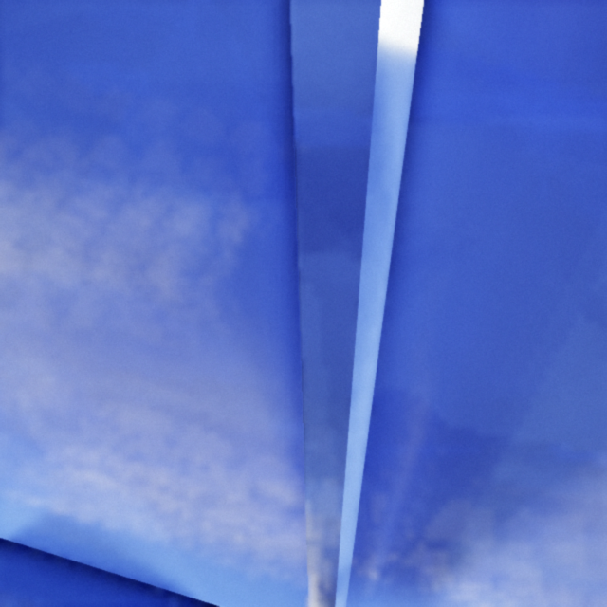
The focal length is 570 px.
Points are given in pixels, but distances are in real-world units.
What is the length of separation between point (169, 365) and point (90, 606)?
0.07 metres

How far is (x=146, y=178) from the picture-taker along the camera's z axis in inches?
1.51

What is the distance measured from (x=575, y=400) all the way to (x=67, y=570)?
0.10 meters

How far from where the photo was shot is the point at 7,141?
3.9cm

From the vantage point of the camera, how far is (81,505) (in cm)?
8.5

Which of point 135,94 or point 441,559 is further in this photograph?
point 441,559

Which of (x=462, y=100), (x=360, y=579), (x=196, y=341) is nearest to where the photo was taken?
(x=462, y=100)

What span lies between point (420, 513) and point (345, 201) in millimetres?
44

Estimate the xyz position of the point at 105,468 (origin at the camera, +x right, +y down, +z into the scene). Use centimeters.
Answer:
(-2.5, 2.1, 7.3)

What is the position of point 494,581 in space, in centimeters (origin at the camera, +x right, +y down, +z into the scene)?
(2.2, 3.2, 6.5)

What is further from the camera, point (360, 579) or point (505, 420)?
point (360, 579)

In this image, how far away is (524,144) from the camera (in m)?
0.03

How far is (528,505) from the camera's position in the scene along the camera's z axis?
0.172ft

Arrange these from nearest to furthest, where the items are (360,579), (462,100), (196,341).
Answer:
(462,100)
(196,341)
(360,579)

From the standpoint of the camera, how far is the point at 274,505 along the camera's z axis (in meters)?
0.07

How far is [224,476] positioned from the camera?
66mm

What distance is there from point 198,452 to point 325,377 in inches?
1.32

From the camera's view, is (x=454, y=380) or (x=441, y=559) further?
(x=441, y=559)

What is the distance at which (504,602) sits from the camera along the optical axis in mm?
68

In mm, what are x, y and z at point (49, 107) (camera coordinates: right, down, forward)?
(-16, -12, 36)

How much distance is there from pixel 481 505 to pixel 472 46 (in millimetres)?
43

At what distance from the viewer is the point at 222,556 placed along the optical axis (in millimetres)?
84
